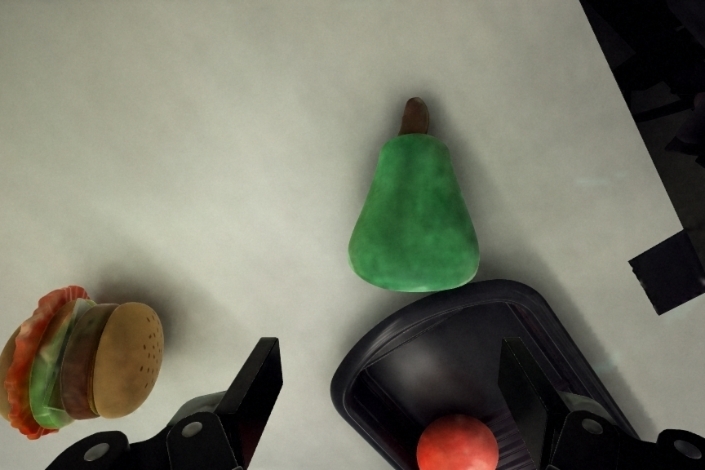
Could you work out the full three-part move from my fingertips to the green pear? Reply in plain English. The displacement from the fingertips to the green pear in the end-effector frame is 1.3 centimeters to the right, 5.1 centimeters up and 2.8 centimeters forward.
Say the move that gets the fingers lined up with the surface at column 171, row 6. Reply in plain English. Depth aside, aligning with the surface at column 171, row 6 needs a move of 11.3 centimeters to the left and 14.9 centimeters up.
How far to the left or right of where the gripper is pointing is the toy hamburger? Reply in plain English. The lateral offset of the toy hamburger from the gripper fingertips is 17.8 centimeters to the left.
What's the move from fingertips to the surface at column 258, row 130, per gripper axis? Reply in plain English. Getting the fingertips onto the surface at column 258, row 130 requires moving 7.6 centimeters to the left, 8.7 centimeters up and 8.0 centimeters forward.
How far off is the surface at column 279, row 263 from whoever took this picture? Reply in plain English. Seen from the camera, the surface at column 279, row 263 lies at a depth of 22.2 centimeters.
